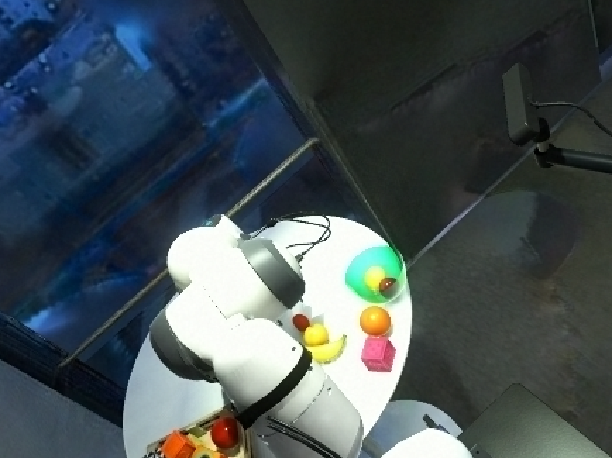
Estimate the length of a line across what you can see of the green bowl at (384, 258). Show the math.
True size ≈ 15.0 cm
Opposite edges: (345, 283), (404, 268)
Size in the image = √((404 − 345)² + (283 − 268)²) = 61 px
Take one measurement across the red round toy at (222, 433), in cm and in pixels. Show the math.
True size ≈ 6.5 cm
Opposite edges: (210, 433), (238, 433)
Size in the image = 238 − 210 = 28 px
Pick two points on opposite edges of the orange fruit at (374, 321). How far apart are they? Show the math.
True size ≈ 6.9 cm
Opposite edges: (359, 321), (390, 321)
Size in the image = 390 − 359 = 31 px
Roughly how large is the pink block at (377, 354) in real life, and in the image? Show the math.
True size ≈ 8.3 cm
Opposite edges: (373, 371), (382, 337)
Size in the image = √((382 − 373)² + (371 − 337)²) = 35 px
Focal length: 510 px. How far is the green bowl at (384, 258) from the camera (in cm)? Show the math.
Distance from the camera = focal length × true size / size in the image = 510 × 15.0 / 61 = 125.4 cm
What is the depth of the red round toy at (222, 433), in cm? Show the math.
Distance from the camera = focal length × true size / size in the image = 510 × 6.5 / 28 = 118.4 cm
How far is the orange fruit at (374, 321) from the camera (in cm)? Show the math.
Distance from the camera = focal length × true size / size in the image = 510 × 6.9 / 31 = 113.5 cm
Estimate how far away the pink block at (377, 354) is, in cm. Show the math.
Distance from the camera = focal length × true size / size in the image = 510 × 8.3 / 35 = 120.9 cm
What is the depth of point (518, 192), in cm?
266.4
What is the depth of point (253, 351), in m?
0.564
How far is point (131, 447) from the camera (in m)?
1.398
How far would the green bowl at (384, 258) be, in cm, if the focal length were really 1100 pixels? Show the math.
Distance from the camera = focal length × true size / size in the image = 1100 × 15.0 / 61 = 270.5 cm
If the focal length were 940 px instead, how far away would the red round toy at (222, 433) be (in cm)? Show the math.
Distance from the camera = focal length × true size / size in the image = 940 × 6.5 / 28 = 218.2 cm
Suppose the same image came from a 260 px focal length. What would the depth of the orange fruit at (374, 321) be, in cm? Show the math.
Distance from the camera = focal length × true size / size in the image = 260 × 6.9 / 31 = 57.9 cm
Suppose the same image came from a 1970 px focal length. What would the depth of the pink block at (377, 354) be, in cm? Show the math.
Distance from the camera = focal length × true size / size in the image = 1970 × 8.3 / 35 = 467.2 cm
